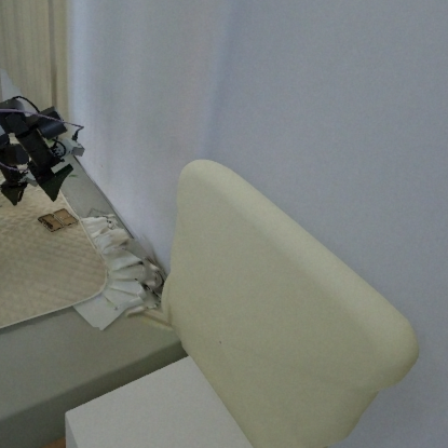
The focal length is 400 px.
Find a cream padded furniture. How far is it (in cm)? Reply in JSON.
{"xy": [269, 287], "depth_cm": 80.1}
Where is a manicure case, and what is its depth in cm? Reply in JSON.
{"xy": [67, 219], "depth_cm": 155.9}
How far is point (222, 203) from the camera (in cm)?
89.2
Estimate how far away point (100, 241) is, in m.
1.472
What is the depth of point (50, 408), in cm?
101.4
